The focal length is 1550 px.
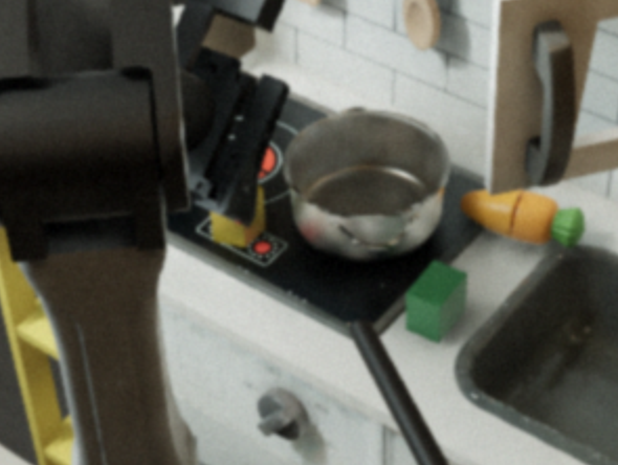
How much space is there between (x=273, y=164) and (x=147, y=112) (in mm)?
581

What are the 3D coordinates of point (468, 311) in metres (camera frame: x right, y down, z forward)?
(0.112, 0.055, 1.094)

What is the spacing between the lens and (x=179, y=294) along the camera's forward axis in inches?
43.91

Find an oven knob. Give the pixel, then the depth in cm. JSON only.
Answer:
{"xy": [292, 426], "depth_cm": 110.5}

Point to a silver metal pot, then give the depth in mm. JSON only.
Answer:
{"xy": [388, 208], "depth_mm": 1170}

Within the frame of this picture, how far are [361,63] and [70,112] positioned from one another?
25.61 inches

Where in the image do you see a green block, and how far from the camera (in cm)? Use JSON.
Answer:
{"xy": [424, 302], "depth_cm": 105.3}

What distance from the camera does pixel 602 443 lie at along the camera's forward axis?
1077 mm

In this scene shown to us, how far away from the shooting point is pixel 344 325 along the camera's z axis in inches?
42.63

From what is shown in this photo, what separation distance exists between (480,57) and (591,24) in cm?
44.8

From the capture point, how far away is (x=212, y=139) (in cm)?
103.0

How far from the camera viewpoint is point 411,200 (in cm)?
117.6

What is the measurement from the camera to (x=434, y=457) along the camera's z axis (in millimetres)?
540

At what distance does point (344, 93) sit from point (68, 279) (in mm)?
638

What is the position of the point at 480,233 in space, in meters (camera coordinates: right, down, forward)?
(0.128, 0.001, 1.152)

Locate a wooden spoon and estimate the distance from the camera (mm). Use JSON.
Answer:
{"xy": [417, 30], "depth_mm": 1172}

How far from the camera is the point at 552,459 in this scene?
0.995 meters

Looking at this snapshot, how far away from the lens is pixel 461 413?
1.025 meters
